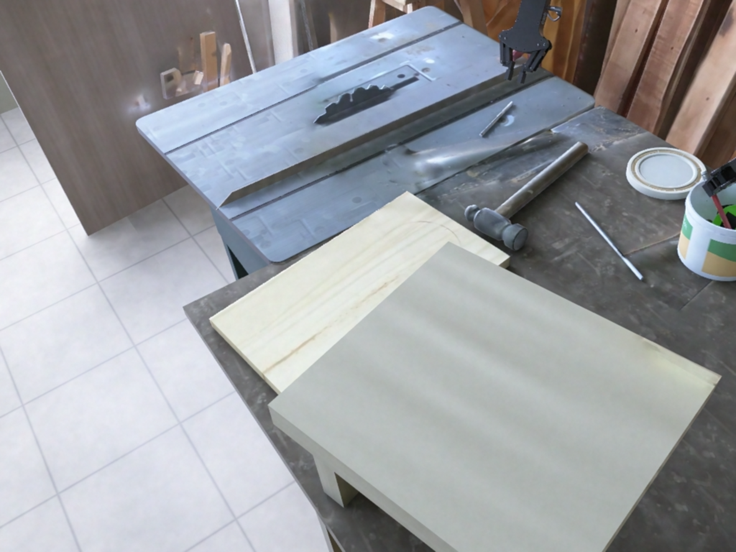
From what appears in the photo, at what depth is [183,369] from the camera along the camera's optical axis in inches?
82.68

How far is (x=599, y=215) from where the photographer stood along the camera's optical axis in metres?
1.055

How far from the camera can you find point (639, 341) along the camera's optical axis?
67.2cm

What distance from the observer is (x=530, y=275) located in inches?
38.85

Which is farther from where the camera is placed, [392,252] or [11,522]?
[11,522]

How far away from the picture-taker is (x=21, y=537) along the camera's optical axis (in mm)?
1782

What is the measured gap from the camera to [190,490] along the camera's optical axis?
1823 millimetres

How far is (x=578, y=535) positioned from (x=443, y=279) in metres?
0.292

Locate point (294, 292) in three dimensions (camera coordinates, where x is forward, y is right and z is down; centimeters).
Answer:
(98.8, -10.0, 2.3)

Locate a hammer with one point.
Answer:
[491,223]

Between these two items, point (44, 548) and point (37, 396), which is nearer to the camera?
point (44, 548)

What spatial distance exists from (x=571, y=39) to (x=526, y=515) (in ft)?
6.516

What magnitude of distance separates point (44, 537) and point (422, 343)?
148.2 centimetres

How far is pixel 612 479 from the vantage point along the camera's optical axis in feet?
1.904

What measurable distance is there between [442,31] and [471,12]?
0.626 meters

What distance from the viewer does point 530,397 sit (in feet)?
2.110

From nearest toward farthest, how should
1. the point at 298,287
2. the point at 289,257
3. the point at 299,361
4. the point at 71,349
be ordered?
the point at 299,361
the point at 298,287
the point at 289,257
the point at 71,349

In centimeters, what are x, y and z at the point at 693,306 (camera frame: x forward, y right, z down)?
(92.0, 41.1, 3.9)
